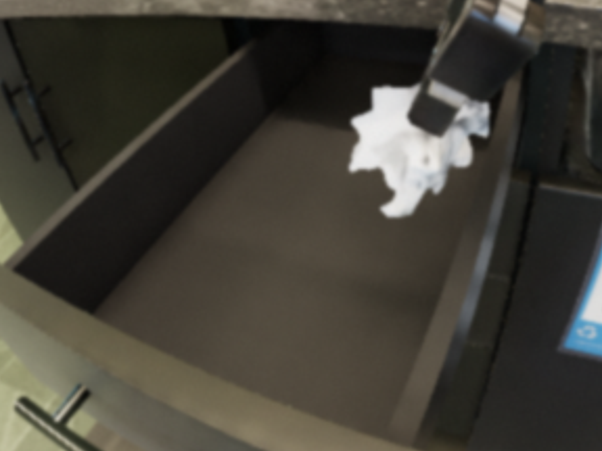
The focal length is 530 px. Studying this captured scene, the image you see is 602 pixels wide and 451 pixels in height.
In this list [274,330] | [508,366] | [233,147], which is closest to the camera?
[274,330]

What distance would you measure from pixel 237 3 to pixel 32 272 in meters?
0.293

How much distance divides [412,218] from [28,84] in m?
0.574

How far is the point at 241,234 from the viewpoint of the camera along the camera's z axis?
0.425 meters

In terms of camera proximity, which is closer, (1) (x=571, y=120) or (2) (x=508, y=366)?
(1) (x=571, y=120)

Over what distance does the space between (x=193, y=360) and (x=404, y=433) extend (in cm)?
17.9

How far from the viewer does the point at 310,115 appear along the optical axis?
541 mm

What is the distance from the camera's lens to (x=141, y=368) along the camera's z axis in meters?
0.211

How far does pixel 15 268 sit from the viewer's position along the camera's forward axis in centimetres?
30.5

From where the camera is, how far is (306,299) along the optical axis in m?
0.368

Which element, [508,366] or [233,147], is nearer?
[233,147]

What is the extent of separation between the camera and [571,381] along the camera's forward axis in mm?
623

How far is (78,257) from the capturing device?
0.355 m

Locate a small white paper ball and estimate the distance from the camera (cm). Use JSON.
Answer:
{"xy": [383, 143], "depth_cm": 25.8}

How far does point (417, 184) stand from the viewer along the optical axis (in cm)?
27.2

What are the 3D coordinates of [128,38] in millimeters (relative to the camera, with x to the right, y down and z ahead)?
(-202, -213, 558)

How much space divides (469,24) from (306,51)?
46.5 cm

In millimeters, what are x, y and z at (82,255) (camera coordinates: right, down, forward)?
(-157, 25, 358)
